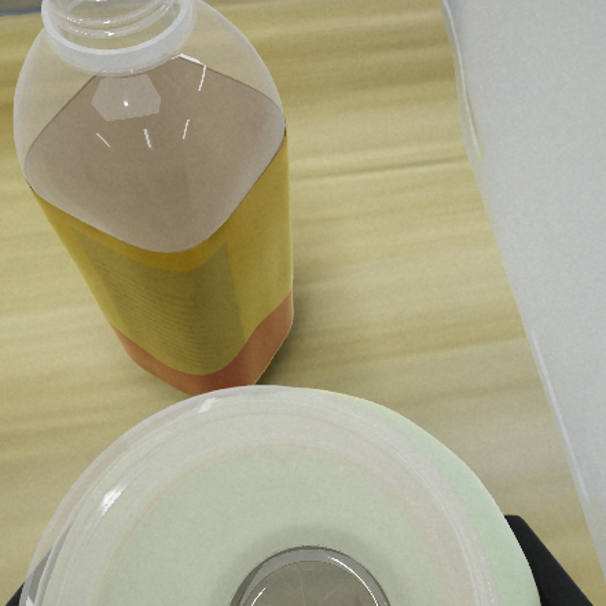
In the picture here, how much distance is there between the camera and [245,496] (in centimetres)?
15.7

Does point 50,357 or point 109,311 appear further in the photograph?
point 50,357

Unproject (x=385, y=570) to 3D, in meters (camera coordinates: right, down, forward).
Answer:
(0.028, 0.092, 0.226)

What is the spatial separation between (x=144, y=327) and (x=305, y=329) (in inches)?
3.38

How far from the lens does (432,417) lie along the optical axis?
260mm

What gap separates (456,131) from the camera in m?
0.33

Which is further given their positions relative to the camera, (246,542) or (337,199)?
(337,199)

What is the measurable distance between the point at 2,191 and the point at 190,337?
17.0cm

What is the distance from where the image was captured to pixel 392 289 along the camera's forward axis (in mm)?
286

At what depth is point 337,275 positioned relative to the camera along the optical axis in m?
0.29

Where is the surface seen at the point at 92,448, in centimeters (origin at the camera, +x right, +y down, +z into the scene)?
(-8.1, 5.6, 25.4)

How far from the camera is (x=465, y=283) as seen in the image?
287mm

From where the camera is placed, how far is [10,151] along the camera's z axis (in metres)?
0.32

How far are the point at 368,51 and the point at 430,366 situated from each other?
17.9 cm

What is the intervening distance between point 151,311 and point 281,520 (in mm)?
78

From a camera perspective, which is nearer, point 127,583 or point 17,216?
point 127,583

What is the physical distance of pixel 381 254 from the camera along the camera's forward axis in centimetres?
29.4

